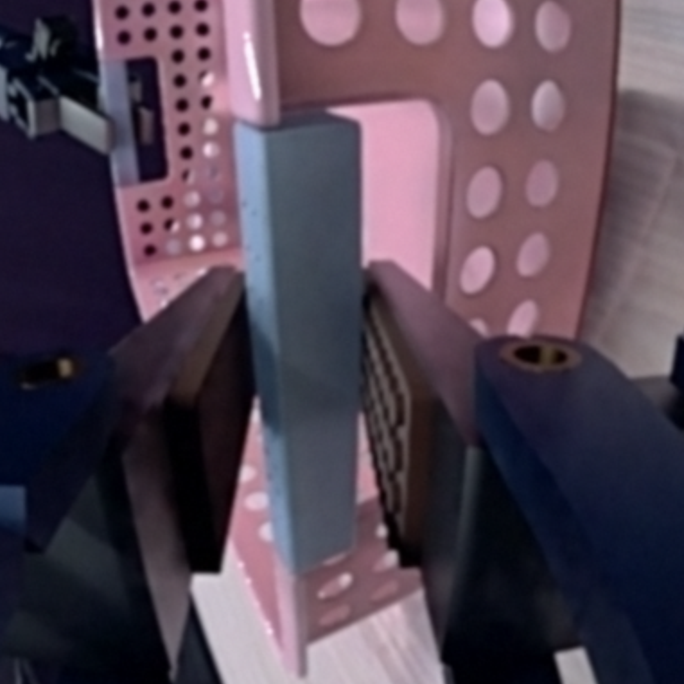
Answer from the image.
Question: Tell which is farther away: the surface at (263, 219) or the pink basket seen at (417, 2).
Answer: the pink basket seen at (417, 2)

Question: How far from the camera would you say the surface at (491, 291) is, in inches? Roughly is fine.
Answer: 4 in

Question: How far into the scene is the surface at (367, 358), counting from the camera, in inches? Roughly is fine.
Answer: 3 in

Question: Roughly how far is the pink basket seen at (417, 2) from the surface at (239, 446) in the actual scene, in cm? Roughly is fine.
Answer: 14 cm

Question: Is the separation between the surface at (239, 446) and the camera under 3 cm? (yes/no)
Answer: no

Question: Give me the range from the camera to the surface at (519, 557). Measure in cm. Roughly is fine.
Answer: 4 cm

